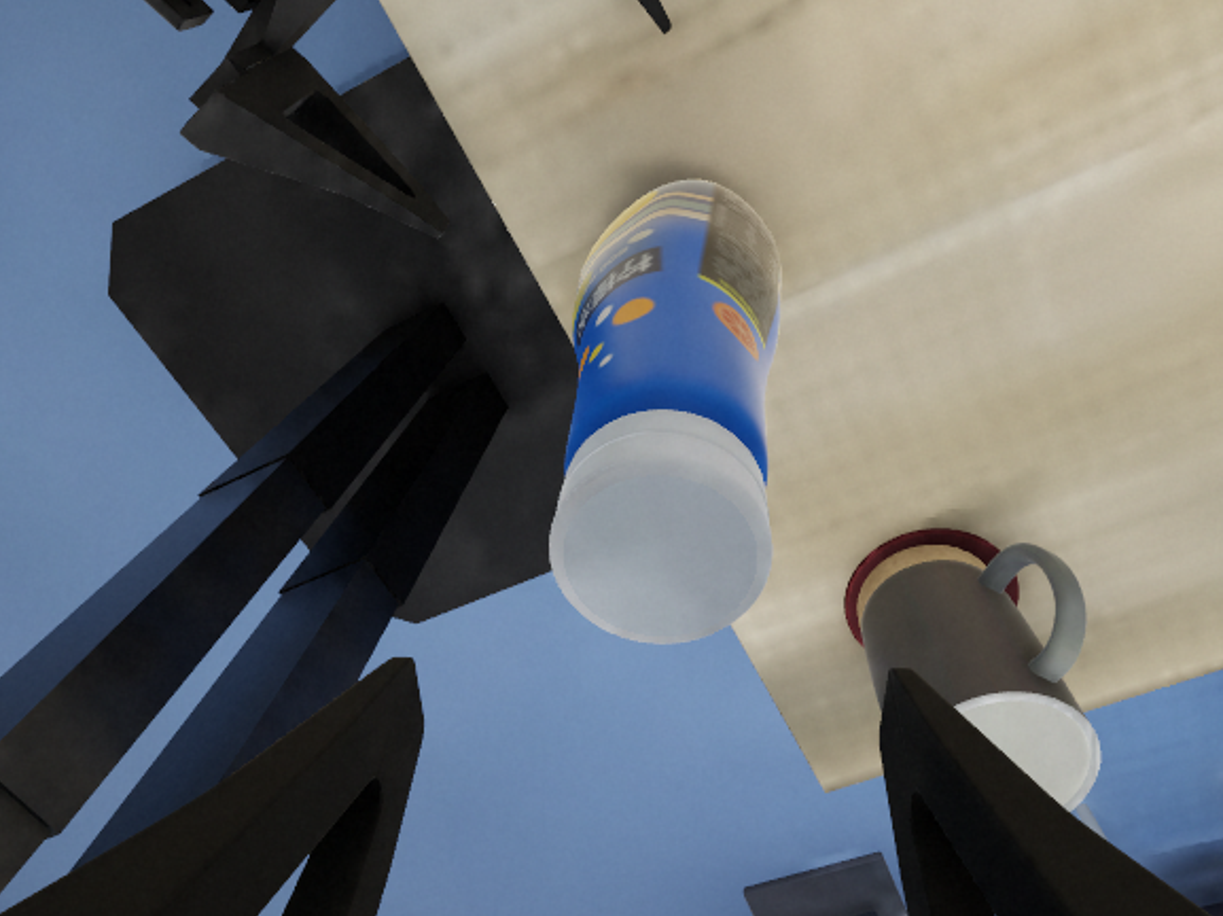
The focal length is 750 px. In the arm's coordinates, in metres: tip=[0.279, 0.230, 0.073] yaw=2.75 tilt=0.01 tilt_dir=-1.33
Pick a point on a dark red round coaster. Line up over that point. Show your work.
Dark red round coaster: at (855, 582)
Where the gripper would land: (660, 557)
Offset right in the image ≈ 0.093 m
Offset up in the image ≈ -0.171 m
Image right, in the arm's axes = (cos(yaw), sin(yaw)) = (cos(2.75), sin(2.75)) = (-0.924, 0.382)
Image up, in the arm's axes = (-sin(yaw), cos(yaw)) = (-0.382, -0.924)
Move = offset right × image right + offset up × image up = 0.093 × (-0.924, 0.382) + (-0.171) × (-0.382, -0.924) = (-0.021, 0.194) m
New position = tip + move = (0.279, 0.230) + (-0.021, 0.194) = (0.258, 0.424) m
Distance to move = √((-0.021)² + 0.194²) = 0.195 m
Lined up already (within 0.02 m)? 0.195 ≥ 0.02, so no
